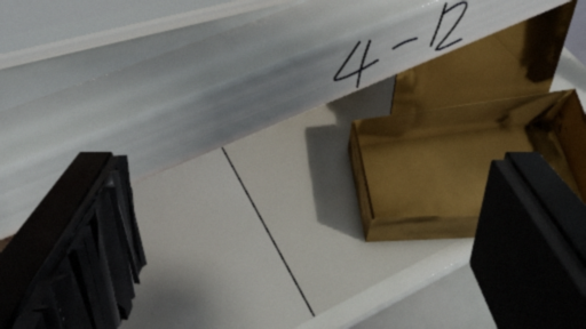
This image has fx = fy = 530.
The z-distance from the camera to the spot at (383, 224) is 78.1 cm.
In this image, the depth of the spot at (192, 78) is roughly 23.0 cm.
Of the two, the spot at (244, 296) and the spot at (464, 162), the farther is the spot at (464, 162).
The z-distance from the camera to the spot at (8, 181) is 21.1 cm.
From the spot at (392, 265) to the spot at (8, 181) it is 67.7 cm.
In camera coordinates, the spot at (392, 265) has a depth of 81.6 cm.
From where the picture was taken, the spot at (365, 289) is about 79.7 cm away.
